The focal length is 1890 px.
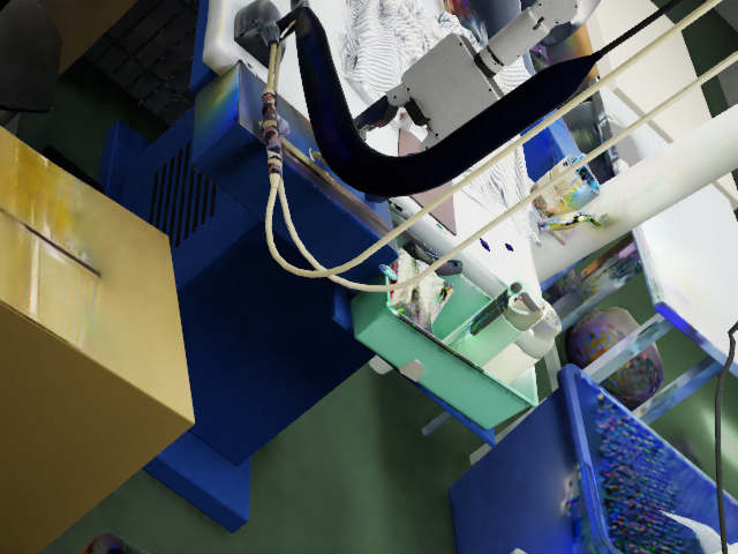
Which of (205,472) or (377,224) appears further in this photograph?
(205,472)

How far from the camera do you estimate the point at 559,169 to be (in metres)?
3.893

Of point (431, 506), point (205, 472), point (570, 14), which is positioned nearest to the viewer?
point (570, 14)

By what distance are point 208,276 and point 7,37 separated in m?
0.658

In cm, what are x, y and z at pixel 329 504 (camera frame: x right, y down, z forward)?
(-8.7, 49.8, 413.6)

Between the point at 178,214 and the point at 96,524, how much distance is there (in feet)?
2.338

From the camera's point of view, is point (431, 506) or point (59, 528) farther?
point (431, 506)

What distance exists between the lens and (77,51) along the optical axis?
4372 mm

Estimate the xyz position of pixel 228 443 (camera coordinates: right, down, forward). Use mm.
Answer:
(-281, 335, 3802)

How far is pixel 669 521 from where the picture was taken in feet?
15.431

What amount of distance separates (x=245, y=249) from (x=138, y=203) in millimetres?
600

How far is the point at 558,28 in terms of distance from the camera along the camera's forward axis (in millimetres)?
4505

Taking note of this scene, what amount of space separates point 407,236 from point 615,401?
136.8 cm

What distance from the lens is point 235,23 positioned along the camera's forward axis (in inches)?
126.96

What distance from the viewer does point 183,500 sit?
371.3cm

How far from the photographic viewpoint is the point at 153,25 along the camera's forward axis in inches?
178.33

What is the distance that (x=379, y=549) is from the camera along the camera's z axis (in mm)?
4182
